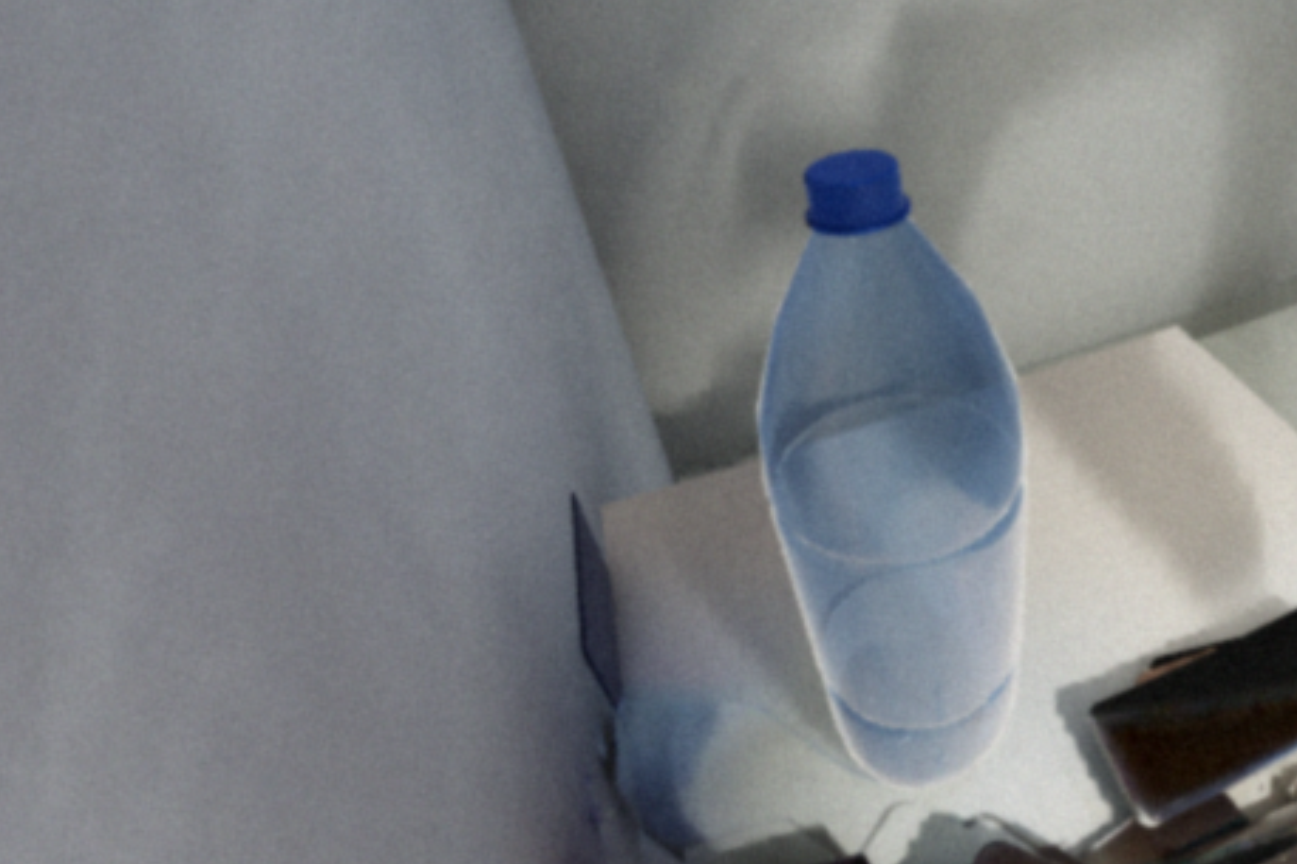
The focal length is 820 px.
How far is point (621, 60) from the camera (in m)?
1.241
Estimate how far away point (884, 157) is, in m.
0.237
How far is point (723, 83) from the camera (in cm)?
128.2
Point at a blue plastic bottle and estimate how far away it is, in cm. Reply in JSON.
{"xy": [890, 440], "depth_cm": 24.7}
